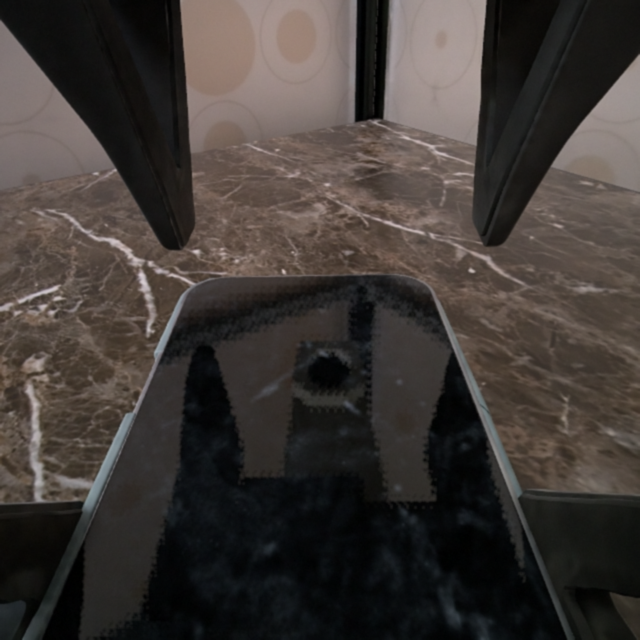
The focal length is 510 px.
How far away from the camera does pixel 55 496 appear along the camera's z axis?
192 millimetres

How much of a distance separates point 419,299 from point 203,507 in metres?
0.08

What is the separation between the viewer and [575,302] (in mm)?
298

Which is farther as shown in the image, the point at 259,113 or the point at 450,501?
the point at 259,113

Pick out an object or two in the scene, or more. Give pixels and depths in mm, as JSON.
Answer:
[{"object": "light blue phone case", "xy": [48, 601], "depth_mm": 71}]

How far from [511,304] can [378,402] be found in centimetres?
21.7

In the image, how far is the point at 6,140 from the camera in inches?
20.16

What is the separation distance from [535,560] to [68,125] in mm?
598

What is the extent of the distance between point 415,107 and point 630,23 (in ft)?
2.11

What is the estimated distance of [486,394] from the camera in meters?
0.23

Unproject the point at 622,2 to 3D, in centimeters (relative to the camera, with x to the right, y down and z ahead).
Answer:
(4.6, -4.8, 7.7)

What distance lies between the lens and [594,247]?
35.6 cm

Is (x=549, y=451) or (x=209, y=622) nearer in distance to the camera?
(x=209, y=622)

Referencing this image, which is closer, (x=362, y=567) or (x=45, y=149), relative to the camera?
(x=362, y=567)

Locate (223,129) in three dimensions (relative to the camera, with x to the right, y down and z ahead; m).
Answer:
(-0.119, -0.236, 0.635)

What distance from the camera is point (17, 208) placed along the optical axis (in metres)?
0.43

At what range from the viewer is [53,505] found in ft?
0.25

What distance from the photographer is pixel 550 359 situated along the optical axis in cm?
25.5
